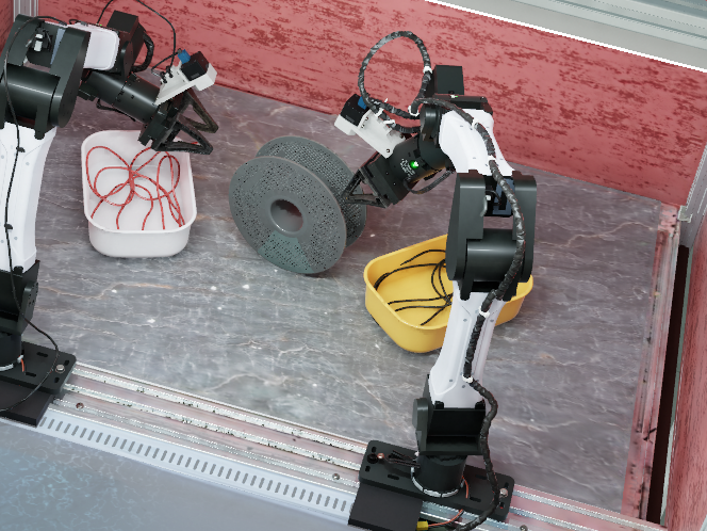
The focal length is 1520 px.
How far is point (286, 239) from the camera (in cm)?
224.5
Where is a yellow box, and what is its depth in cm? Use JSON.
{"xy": [410, 334], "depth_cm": 215.4}
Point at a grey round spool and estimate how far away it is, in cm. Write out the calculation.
Pixel: (299, 172)
Edge pixels: (252, 158), (343, 249)
Size in the image = sqrt((343 - 252)^2 + (249 - 158)^2) = 129 px
True size ≈ 18.7 cm
Distance from the camera = focal length * true size / size in the image = 1520 * 18.7 / 129 = 220.3 cm
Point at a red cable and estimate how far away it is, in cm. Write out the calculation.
Pixel: (134, 172)
Edge pixels: (90, 188), (175, 188)
Size in the image = 175 - 90 = 85 px
True size ≈ 13.0 cm
Distance from the camera = focal length * true size / size in the image = 1520 * 13.0 / 85 = 232.5 cm
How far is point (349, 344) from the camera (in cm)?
218.1
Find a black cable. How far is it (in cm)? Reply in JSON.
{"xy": [415, 300], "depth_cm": 226.8}
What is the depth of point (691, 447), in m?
2.025
